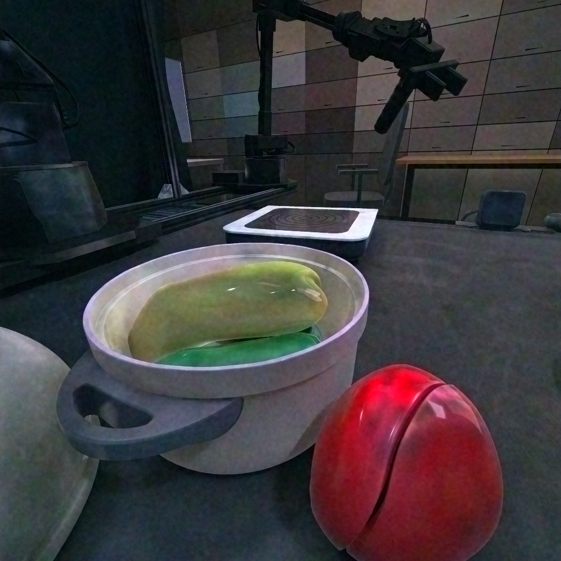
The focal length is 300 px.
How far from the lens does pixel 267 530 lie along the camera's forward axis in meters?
0.097

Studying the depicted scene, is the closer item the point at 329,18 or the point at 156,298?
the point at 156,298

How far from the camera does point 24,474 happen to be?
0.082m

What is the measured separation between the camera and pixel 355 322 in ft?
0.330

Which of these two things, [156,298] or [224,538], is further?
[156,298]

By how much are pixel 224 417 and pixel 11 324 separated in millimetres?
225

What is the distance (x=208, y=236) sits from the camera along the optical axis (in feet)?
1.376

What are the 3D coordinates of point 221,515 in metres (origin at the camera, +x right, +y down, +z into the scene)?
(-0.020, 0.079, 0.101)

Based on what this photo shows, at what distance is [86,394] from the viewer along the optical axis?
93 millimetres

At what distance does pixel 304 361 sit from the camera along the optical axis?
0.088 meters

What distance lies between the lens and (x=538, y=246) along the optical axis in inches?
13.15

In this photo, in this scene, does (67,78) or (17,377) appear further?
(67,78)

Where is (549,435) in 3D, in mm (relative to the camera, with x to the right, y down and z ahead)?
(111, 64, 124)

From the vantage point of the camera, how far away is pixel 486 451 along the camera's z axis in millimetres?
75

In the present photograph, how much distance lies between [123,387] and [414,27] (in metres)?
0.588

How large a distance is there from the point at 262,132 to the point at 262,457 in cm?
74.1
